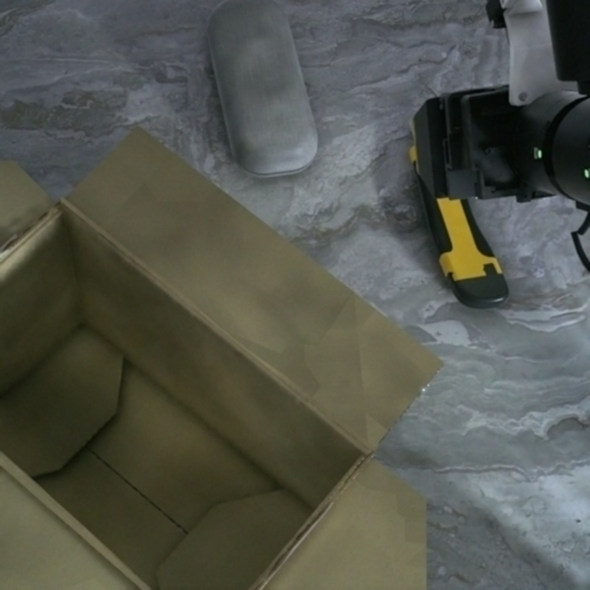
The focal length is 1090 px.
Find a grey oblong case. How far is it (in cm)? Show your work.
Pixel: (253, 44)
Edges: (219, 95), (302, 77)
Apparent size = √((302 − 219)² + (95 − 77)²) = 85 px
Actual size ≈ 6.5 cm
Depth = focal length × actual size ÷ apparent size = 1090 × 6.5 ÷ 85 = 83.4 cm
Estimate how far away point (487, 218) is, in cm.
83.1
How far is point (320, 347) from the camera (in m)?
0.591
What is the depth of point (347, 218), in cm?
82.1
